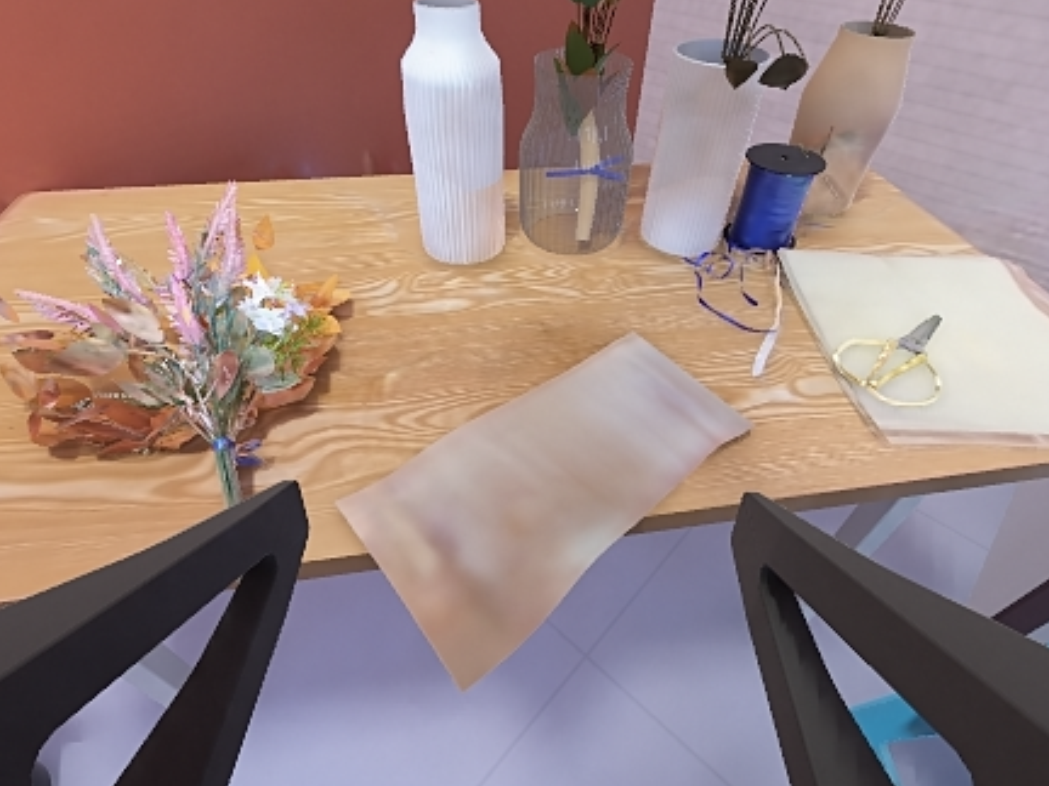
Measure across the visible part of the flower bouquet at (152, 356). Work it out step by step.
True span ≈ 20.5 cm
Endpoints: (97, 446), (236, 221)
Span in the image = sqrt((236 - 97)^2 + (446 - 221)^2) = 264 px
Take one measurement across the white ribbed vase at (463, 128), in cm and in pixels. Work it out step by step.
True span ≈ 9.3 cm
Endpoints: (408, 132), (502, 126)
Span in the image = sqrt((502 - 408)^2 + (132 - 126)^2) = 94 px
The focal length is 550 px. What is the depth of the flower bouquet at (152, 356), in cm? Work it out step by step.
Depth = focal length * true span / span in the image = 550 * 20.5 / 264 = 42.7 cm
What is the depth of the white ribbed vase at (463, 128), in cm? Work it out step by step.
Depth = focal length * true span / span in the image = 550 * 9.3 / 94 = 54.4 cm
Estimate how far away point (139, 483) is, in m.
0.418
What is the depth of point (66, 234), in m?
0.661
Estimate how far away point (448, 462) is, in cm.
42.7
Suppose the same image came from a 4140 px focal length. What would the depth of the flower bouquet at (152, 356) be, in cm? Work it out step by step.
Depth = focal length * true span / span in the image = 4140 * 20.5 / 264 = 321.5 cm
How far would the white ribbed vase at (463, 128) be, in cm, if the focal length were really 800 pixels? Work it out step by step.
Depth = focal length * true span / span in the image = 800 * 9.3 / 94 = 79.1 cm
